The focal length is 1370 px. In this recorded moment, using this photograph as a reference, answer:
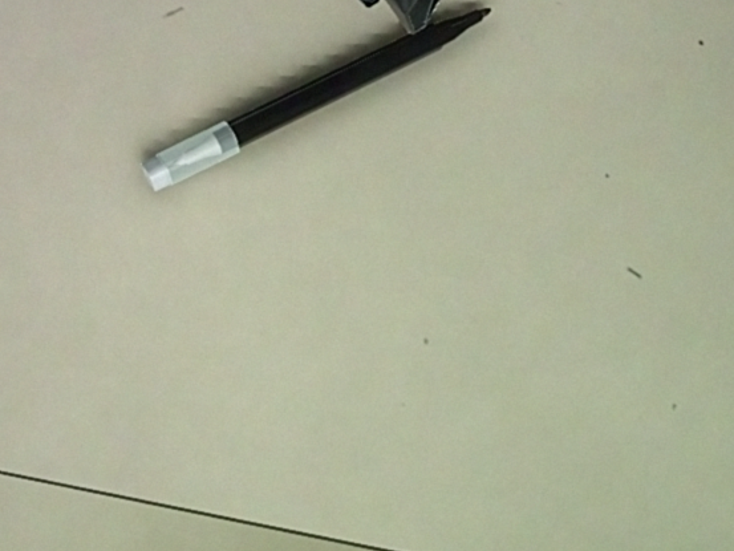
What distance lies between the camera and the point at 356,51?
496 mm

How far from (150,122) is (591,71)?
0.162 m

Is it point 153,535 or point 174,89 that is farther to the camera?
point 174,89

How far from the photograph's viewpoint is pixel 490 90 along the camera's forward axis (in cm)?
49.8

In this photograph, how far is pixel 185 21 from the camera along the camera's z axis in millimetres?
490

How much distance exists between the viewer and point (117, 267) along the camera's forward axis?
1.534 feet

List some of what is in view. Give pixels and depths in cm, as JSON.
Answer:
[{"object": "black marker", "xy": [404, 56], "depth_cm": 48.7}]

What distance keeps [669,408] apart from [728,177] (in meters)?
0.087

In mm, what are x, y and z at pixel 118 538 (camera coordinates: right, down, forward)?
(-81, 86, 448)

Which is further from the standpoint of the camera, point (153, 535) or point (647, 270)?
point (647, 270)

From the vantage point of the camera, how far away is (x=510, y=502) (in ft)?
1.531

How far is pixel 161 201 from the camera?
0.475 metres

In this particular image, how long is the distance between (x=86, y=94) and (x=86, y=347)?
91 mm

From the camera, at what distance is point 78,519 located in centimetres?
44.8

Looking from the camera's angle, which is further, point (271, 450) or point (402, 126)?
point (402, 126)

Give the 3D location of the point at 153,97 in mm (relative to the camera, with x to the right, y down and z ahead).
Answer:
(-76, -63, 483)

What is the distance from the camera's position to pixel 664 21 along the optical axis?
1.682 ft

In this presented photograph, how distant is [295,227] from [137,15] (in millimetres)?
97
